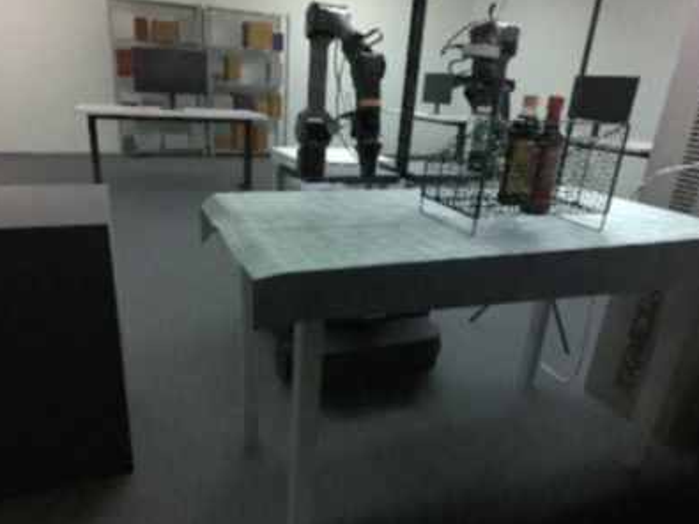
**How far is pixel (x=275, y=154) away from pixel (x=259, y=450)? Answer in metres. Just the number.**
1.18

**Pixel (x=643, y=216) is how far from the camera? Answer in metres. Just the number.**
1.40

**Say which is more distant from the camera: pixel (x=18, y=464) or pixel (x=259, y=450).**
pixel (x=259, y=450)

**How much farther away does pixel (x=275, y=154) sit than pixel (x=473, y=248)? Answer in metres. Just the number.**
1.12

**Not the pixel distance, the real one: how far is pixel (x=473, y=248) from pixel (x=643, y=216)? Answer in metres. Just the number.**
0.68

